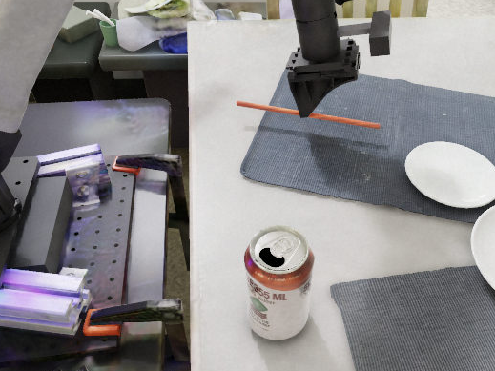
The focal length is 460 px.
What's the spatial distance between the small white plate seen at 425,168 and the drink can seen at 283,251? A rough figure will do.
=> About 34 centimeters
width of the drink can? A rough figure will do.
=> About 6 centimeters
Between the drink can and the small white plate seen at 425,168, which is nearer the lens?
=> The drink can
